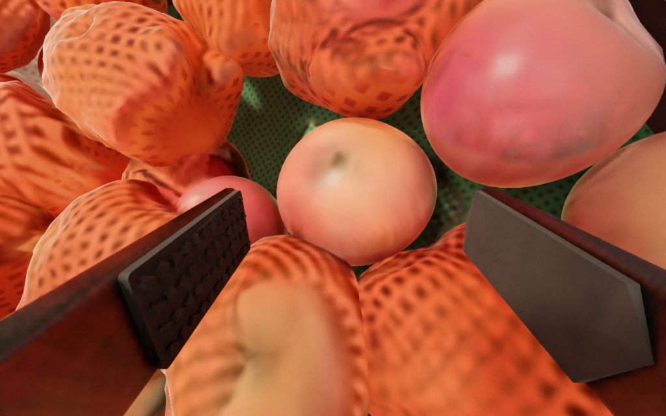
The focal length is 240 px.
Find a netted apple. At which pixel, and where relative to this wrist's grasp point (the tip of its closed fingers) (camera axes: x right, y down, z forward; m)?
(157, 100), offset (-0.094, -0.057, 0.027)

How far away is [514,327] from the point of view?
80mm

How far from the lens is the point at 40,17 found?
19.4cm

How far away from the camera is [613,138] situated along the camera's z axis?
0.08 meters

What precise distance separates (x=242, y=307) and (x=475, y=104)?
0.340 ft

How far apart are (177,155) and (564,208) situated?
199mm

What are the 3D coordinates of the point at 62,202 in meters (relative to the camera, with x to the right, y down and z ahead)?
(-0.169, -0.003, 0.151)

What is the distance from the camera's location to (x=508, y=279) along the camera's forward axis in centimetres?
6.6

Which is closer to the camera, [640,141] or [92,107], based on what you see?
[640,141]

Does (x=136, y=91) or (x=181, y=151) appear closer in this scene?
(x=136, y=91)

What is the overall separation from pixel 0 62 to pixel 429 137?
32.7 centimetres

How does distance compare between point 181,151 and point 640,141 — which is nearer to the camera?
point 640,141

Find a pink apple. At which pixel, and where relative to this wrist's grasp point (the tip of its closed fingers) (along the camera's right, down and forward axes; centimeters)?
(512, 86), offset (4.6, -4.2, -1.7)

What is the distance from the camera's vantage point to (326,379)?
0.08m

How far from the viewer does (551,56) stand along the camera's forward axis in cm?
6.9

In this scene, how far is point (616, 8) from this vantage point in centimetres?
7.7

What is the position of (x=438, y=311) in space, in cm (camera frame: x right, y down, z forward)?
(3.8, 3.8, 8.8)

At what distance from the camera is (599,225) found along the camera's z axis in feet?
0.28

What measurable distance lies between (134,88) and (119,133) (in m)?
0.02
